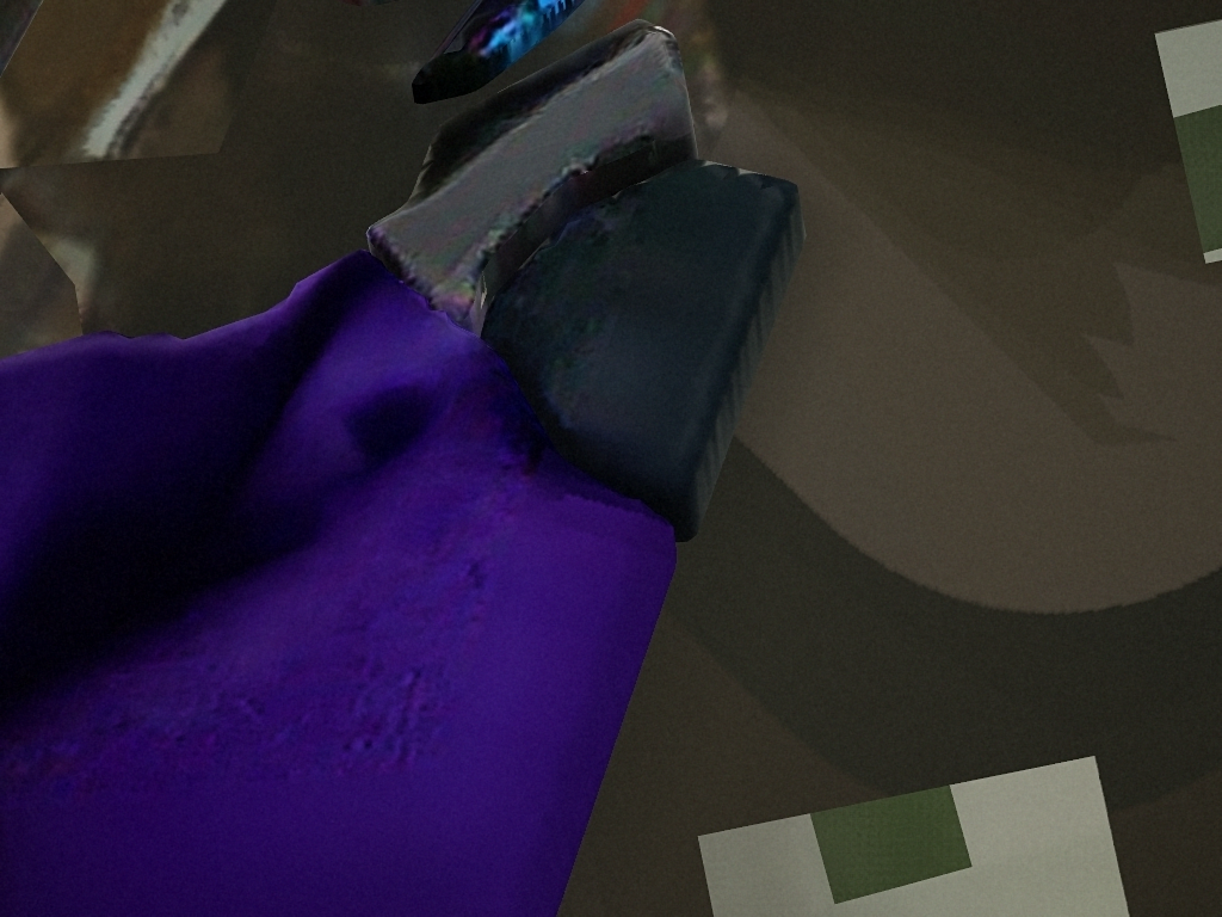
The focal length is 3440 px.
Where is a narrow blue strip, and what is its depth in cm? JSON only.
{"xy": [507, 22], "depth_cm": 59.0}
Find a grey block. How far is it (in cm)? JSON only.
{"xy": [486, 232], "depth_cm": 57.3}
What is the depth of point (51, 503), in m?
0.572
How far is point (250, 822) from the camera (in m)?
0.564
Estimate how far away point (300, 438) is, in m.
0.571
